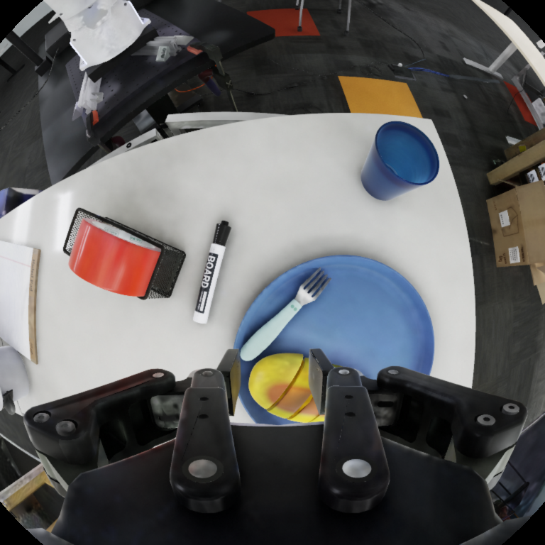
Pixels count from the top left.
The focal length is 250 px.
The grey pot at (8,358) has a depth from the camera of 255 millimetres.
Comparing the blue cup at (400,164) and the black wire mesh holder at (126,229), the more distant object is the blue cup.
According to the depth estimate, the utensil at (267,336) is 264 millimetres from the camera.
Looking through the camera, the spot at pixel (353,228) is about 280 millimetres away.
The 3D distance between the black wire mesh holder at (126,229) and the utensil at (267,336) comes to 193 millimetres.
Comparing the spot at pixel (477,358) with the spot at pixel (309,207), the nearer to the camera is the spot at pixel (309,207).
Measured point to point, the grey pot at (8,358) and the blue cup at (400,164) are 741 millimetres apart.
